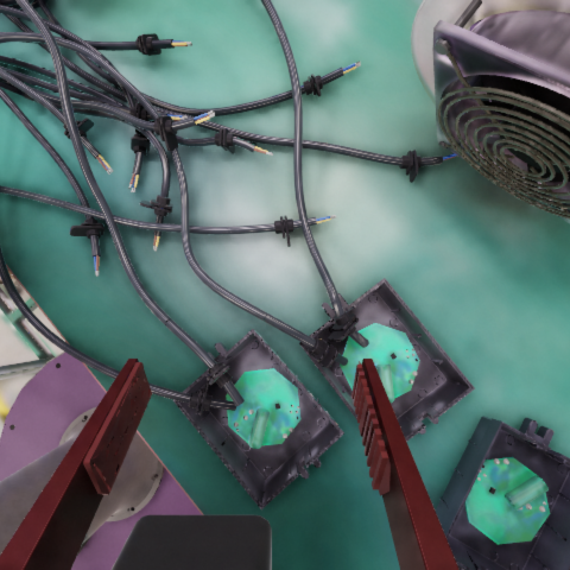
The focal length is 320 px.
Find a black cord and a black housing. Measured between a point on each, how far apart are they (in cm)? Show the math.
Black cord: at (40, 328), depth ≈ 23.8 cm
Black housing: at (289, 422), depth ≈ 22.7 cm
Difference in the image plane ≈ 19.8 cm
Depth difference = 23.8 - 22.7 = 1.1 cm
Straight-line distance = sqrt(difference in the image plane^2 + depth difference^2) = sqrt(19.8^2 + 1.1^2) = 19.8 cm
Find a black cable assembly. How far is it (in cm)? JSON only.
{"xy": [411, 164], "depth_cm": 23.4}
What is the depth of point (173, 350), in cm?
24.2
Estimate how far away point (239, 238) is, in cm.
24.7
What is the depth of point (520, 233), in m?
0.23
